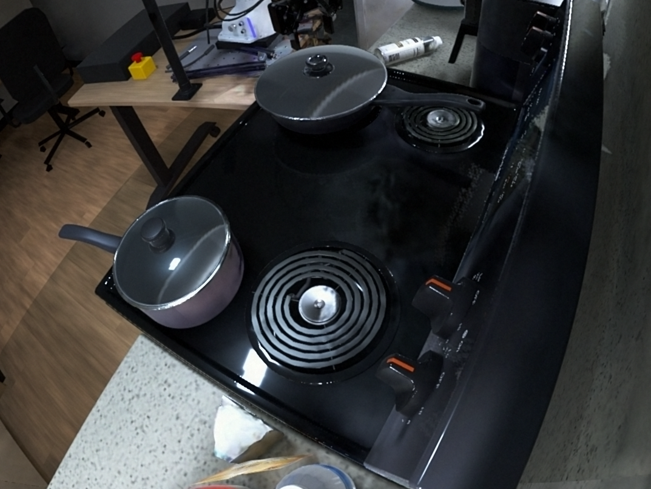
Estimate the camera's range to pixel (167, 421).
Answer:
55.3 centimeters
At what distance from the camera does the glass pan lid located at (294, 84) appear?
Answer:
72.6 centimeters
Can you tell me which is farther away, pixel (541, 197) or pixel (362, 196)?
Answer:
pixel (362, 196)
